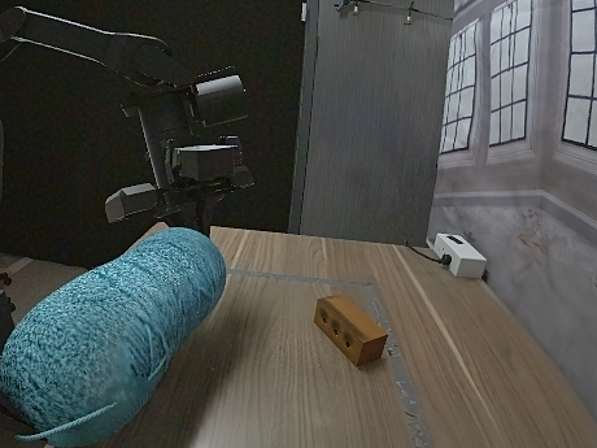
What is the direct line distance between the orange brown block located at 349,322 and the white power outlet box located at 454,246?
Around 414 millimeters
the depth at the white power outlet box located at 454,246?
Around 719 millimeters
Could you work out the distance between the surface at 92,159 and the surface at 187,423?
Around 2036 millimeters
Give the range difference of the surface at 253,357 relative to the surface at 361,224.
Around -1689 millimeters
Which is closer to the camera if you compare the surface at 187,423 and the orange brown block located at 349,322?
The surface at 187,423
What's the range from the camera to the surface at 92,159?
Around 1863 millimeters
